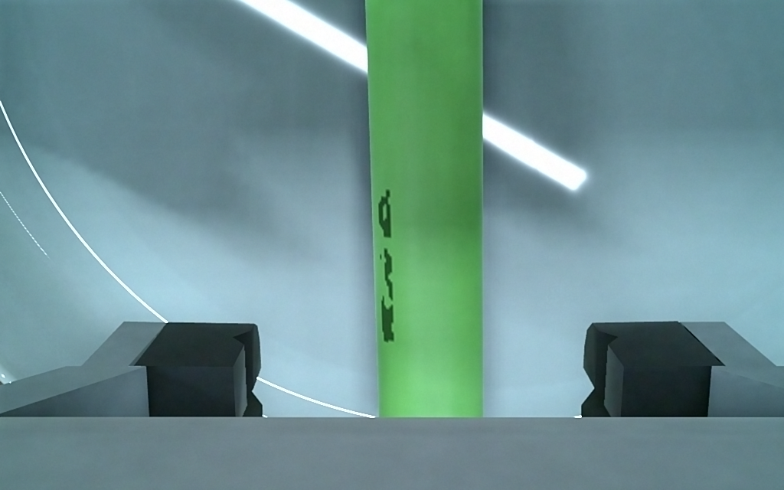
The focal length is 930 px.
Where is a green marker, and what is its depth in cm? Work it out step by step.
Location: (446, 260)
Opposite edges: (372, 209), (483, 207)
Apparent size = √((483 - 372)² + (209 - 207)²) = 111 px
True size ≈ 1.5 cm
Depth = focal length · true size / apparent size = 930 · 1.5 / 111 = 12.6 cm
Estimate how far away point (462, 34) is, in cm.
11.7
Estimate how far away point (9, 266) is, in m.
0.140
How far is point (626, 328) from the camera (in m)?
0.099
